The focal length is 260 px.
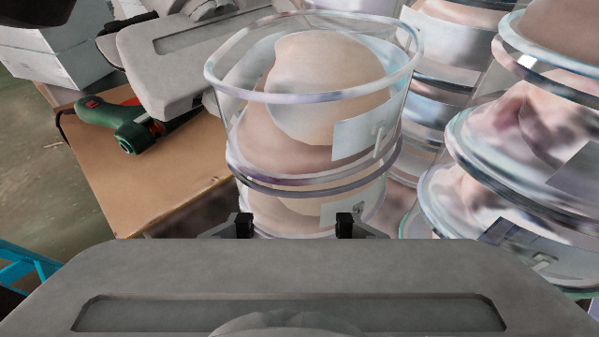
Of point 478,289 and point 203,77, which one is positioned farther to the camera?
point 203,77

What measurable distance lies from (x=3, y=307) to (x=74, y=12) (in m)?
0.48

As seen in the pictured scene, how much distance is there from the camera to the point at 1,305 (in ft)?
1.20

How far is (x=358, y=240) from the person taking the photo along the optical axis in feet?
0.42

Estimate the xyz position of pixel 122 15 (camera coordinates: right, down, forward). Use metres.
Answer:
(-0.544, -0.469, 0.782)

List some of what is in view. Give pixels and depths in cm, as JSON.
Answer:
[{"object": "box", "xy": [71, 63], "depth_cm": 45.2}]

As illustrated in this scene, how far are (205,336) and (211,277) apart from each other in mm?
26

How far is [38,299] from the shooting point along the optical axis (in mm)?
91

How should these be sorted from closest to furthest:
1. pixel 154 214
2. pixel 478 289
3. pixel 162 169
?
1. pixel 478 289
2. pixel 154 214
3. pixel 162 169

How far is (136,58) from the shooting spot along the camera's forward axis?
0.668ft

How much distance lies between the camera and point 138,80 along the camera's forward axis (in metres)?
0.20

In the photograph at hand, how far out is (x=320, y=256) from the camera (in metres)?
0.11

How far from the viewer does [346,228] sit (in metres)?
0.16

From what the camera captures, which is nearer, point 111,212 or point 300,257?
point 300,257

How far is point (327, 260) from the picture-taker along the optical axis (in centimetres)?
11.1

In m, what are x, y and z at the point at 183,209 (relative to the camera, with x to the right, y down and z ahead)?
(-0.132, 0.047, 0.292)

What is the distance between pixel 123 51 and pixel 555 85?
10.64 inches

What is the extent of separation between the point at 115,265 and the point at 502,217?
205 millimetres
